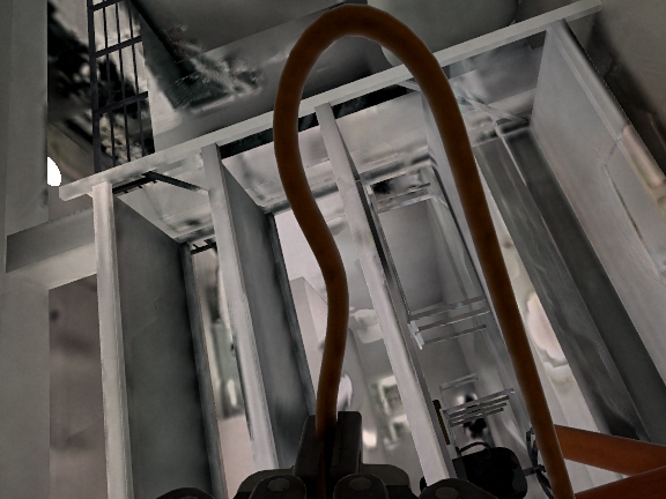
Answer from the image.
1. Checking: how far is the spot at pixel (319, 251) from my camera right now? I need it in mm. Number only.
123
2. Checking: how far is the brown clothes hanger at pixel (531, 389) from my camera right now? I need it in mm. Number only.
132
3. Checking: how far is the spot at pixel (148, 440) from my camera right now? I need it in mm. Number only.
1658
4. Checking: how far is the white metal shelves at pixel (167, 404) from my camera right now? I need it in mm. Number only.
1832
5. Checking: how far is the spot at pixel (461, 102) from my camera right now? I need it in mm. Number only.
1976
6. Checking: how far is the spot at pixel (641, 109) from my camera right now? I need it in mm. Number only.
1635
